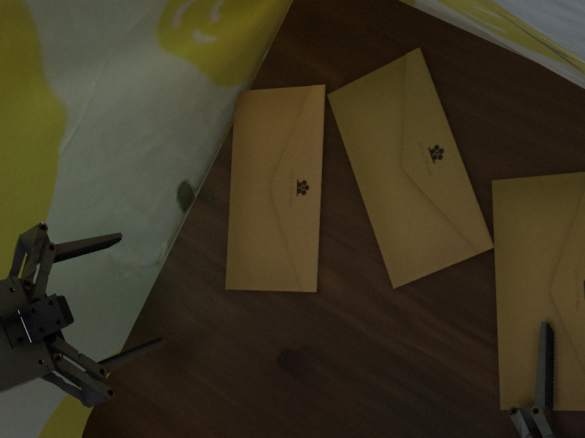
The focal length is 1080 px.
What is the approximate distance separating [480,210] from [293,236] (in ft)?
0.648

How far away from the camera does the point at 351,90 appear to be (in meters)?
1.079

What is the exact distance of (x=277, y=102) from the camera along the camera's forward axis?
1.118 m

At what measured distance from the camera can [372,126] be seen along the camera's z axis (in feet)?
3.491

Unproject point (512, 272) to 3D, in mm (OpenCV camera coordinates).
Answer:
(201, 49, 982)

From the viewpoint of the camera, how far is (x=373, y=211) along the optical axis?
105.4 centimetres

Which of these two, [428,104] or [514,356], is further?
[428,104]

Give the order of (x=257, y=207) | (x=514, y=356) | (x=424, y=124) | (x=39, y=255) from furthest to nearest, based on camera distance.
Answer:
(x=257, y=207) → (x=424, y=124) → (x=514, y=356) → (x=39, y=255)

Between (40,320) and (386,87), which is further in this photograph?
(386,87)

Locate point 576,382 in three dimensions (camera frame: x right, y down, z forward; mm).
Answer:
(250, 144, 945)

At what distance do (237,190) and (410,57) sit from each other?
0.230 m

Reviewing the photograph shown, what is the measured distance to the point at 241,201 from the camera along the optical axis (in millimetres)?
1127

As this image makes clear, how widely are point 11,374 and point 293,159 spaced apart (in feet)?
1.309

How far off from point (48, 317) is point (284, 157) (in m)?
0.356

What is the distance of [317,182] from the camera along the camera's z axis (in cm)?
108.6

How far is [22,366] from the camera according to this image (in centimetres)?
82.5

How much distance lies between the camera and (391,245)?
3.416 ft

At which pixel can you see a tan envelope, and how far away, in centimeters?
[435, 201], 102.2 centimeters
